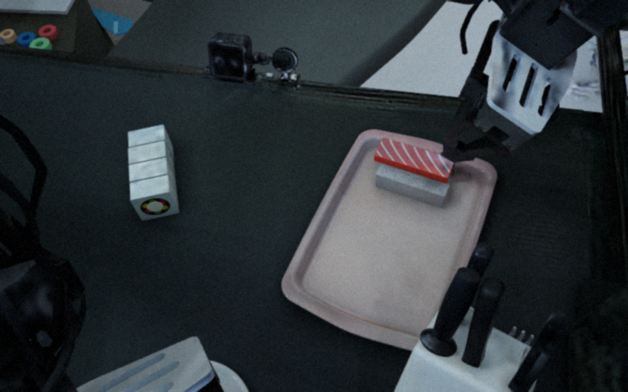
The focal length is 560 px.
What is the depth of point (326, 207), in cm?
55.0
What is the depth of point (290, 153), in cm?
61.1
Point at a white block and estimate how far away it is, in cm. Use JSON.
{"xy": [138, 140], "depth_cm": 58.4}
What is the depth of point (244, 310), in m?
0.510
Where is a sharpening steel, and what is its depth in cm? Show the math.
Pixel: (455, 313)
Edge pixels: (433, 353), (474, 270)
Size in pixels = √((474 - 433)² + (353 - 270)²) = 93 px
Physical size ≈ 5.7 cm
Depth = focal length · physical size / size in pixels = 560 · 5.7 / 93 = 34.3 cm
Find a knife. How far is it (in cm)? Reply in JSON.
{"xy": [555, 322], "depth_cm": 30.5}
